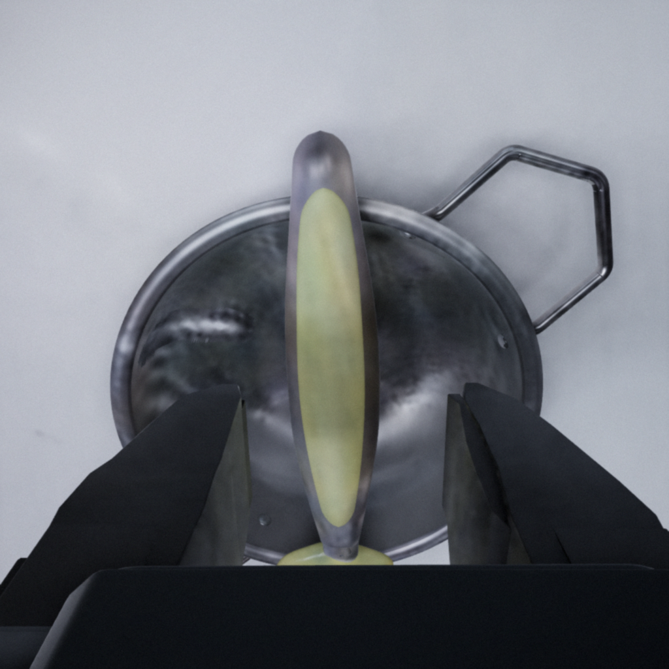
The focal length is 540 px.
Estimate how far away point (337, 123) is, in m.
0.13
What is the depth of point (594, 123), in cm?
12.8
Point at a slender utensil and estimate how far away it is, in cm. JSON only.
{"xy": [338, 279], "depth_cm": 10.3}
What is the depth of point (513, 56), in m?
0.12
